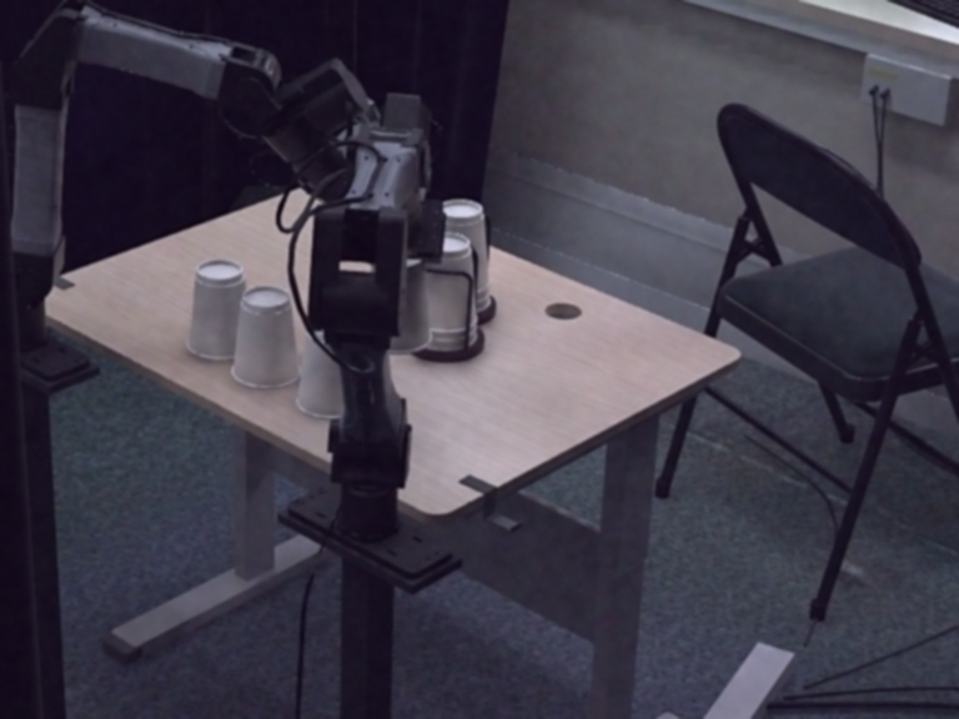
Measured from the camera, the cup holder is 9.4 ft away.
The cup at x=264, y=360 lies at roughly 9.1 ft from the camera.
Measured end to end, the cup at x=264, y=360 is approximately 0.4 ft.
